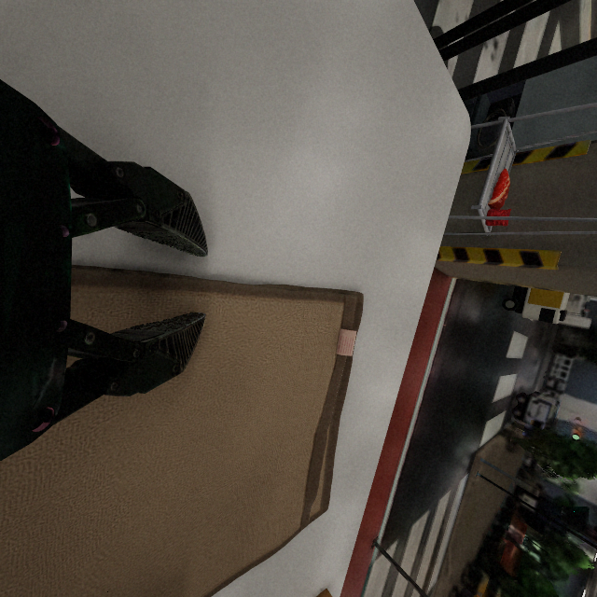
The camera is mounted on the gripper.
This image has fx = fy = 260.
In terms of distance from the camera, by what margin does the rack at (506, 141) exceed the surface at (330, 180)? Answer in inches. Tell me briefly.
The gap is 47.1 in.
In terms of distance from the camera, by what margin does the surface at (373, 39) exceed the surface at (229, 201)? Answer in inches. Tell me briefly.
The gap is 2.4 in.
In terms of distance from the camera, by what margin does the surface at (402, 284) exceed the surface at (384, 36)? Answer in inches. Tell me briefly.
The gap is 4.9 in.
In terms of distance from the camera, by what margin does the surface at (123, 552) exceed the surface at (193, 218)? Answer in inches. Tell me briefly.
The gap is 1.6 in.
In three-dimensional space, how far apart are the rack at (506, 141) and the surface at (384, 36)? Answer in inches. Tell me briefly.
That's roughly 67.8 in.
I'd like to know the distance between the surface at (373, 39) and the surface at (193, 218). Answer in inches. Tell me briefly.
They're about 11.1 in apart.
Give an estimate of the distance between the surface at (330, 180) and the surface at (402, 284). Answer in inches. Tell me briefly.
approx 8.2 in
